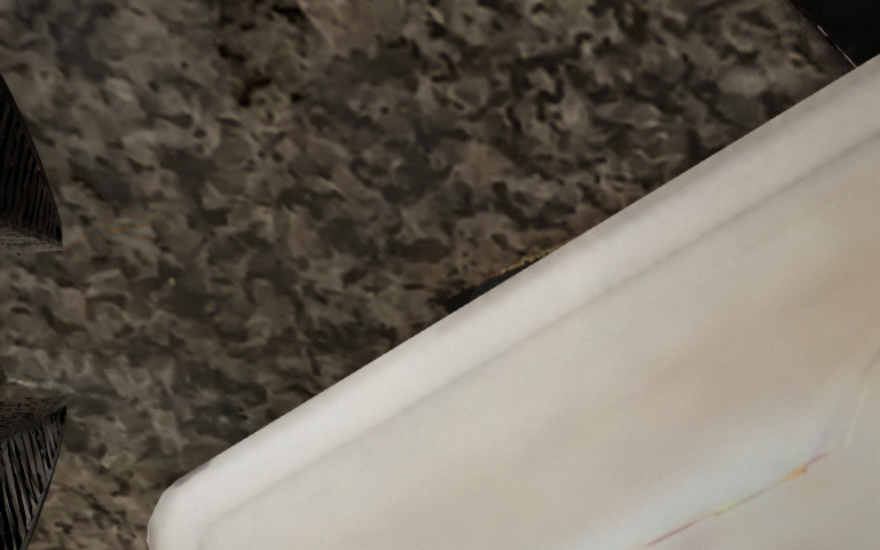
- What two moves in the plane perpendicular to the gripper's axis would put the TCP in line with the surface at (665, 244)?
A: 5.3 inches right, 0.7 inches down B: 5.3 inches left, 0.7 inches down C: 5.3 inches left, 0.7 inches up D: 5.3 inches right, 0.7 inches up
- D
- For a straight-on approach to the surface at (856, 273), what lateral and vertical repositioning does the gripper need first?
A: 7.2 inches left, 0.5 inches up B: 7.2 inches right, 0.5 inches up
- B
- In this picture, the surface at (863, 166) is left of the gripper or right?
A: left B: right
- B
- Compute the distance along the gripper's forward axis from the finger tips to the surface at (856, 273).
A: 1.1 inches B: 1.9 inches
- B
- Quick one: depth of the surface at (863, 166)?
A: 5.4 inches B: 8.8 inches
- B
